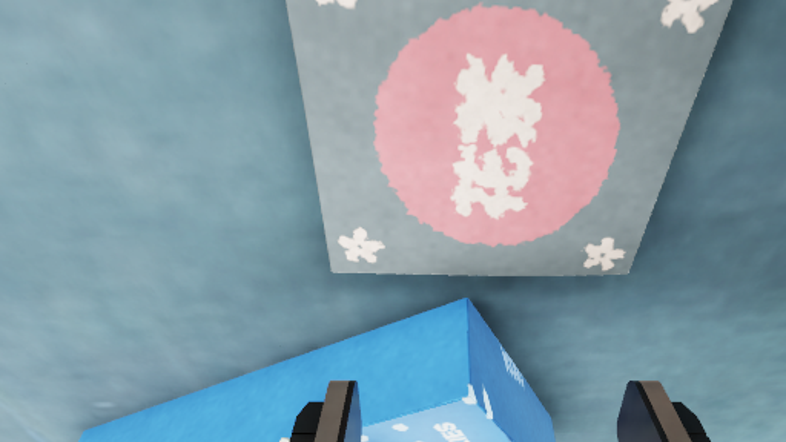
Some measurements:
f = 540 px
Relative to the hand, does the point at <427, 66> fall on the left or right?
left
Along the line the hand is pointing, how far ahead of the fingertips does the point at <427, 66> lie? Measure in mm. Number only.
26
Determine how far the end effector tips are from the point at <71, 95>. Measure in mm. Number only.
141
